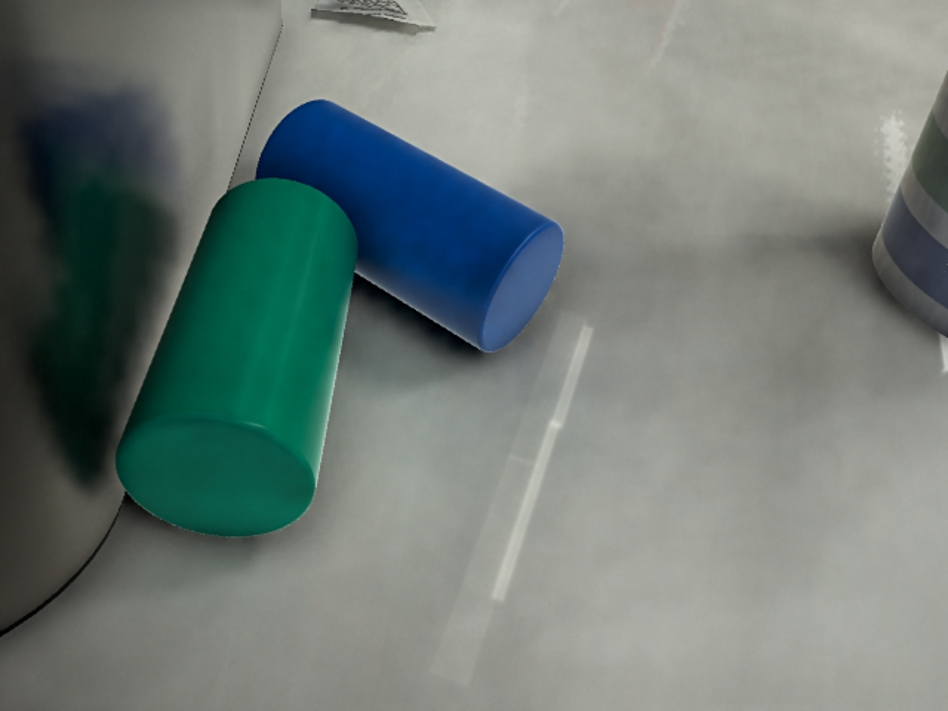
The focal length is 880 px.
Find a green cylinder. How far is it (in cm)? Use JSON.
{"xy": [182, 454], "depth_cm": 12.5}
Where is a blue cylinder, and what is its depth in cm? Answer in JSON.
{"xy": [433, 212], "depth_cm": 16.7}
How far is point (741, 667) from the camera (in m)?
0.138
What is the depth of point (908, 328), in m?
0.211
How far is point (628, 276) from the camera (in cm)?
20.8
